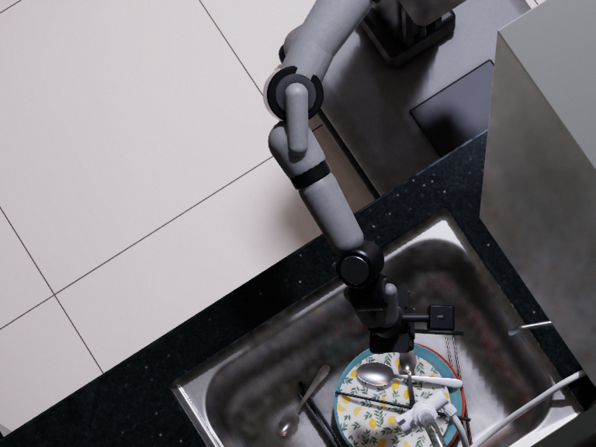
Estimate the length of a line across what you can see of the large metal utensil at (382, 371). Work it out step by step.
Real size ≈ 4.1 cm
Endpoints: (382, 362), (382, 385)
Apparent size = 385 - 362 = 23 px
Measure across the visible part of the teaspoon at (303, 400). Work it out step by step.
Real size ≈ 14.8 cm
Endpoints: (280, 435), (327, 365)
Apparent size = √((327 - 280)² + (435 - 365)²) = 84 px
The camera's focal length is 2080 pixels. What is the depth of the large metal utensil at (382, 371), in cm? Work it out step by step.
Distance from the camera = focal length · real size / apparent size = 2080 · 4.1 / 23 = 370.8 cm
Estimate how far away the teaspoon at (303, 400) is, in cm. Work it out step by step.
Distance from the camera = focal length · real size / apparent size = 2080 · 14.8 / 84 = 366.5 cm
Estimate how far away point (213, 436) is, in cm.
345.6
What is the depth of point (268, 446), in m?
3.65
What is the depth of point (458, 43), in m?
4.24
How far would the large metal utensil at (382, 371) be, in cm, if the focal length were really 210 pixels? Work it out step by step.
Distance from the camera = focal length · real size / apparent size = 210 · 4.1 / 23 = 37.4 cm
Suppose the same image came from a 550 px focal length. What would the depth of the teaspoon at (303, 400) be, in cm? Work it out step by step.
Distance from the camera = focal length · real size / apparent size = 550 · 14.8 / 84 = 96.9 cm
